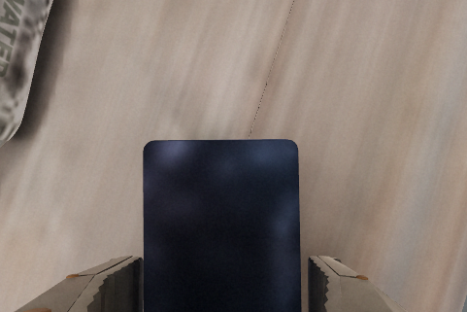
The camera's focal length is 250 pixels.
Robot, how far forward along the approach axis is the spot at (137, 255) from your fingertips?

27 millimeters.

Robot, how far forward along the approach axis is the spot at (132, 253) from your fingertips?

27 millimeters.

Robot, how far forward along the approach axis is the spot at (409, 287) from your fingertips?

27 millimeters.

aligned with the spot at (137, 255) within 22 millimeters?

No.

In the tool frame, what is the left/right and up/down move toward the spot at (132, 253)?

Left 56 millimeters / up 7 millimeters.

To line the hand up with the spot at (409, 287), how far left or right, and how far up or down?

Right 103 millimeters / down 12 millimeters.

